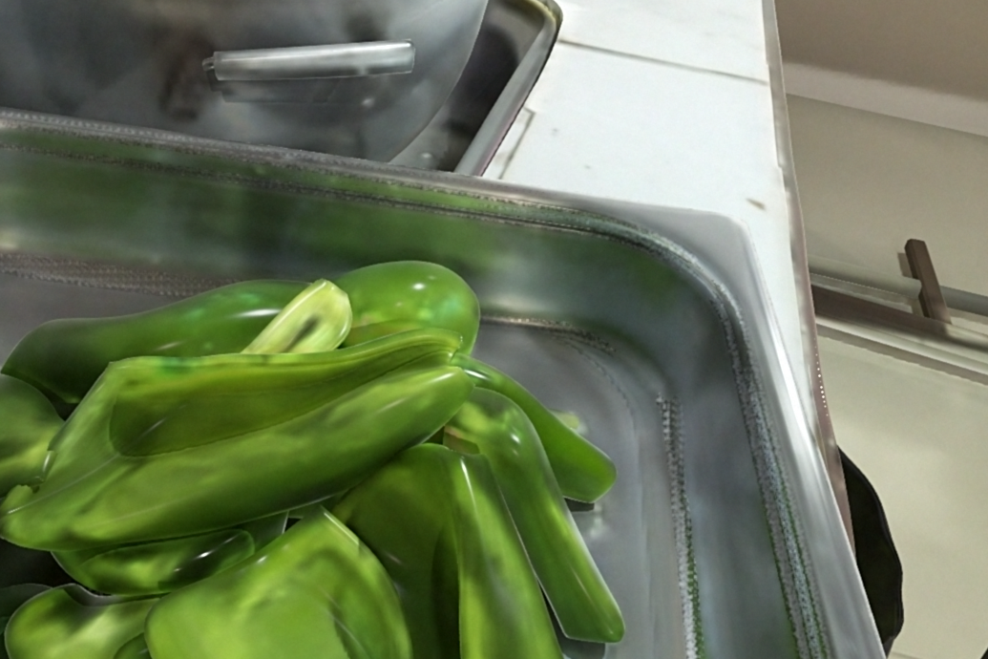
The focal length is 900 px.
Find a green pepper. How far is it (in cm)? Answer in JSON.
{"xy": [187, 426], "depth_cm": 25.5}
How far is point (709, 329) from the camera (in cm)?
31.0
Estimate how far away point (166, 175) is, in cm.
32.9
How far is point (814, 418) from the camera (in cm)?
33.4
